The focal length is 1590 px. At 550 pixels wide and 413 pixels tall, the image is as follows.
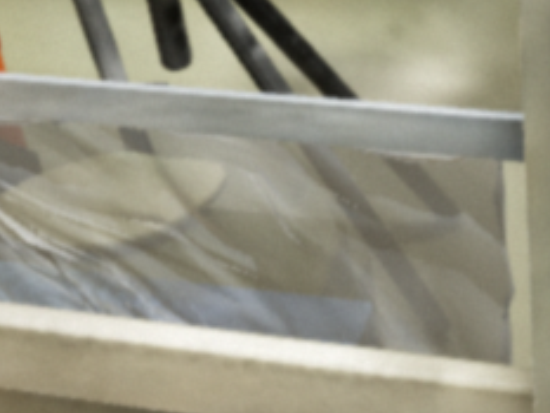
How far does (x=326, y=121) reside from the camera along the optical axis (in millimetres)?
354

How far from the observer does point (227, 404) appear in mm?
418

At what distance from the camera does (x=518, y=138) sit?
1.119 feet

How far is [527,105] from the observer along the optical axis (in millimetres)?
316

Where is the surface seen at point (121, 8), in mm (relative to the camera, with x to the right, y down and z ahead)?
(-74, -95, 764)

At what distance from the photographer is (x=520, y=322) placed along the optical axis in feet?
2.107

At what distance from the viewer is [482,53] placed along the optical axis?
2.366 feet

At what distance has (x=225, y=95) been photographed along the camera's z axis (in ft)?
1.173

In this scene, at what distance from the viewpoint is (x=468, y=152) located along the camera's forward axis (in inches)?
13.68

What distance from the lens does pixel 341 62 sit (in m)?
0.748
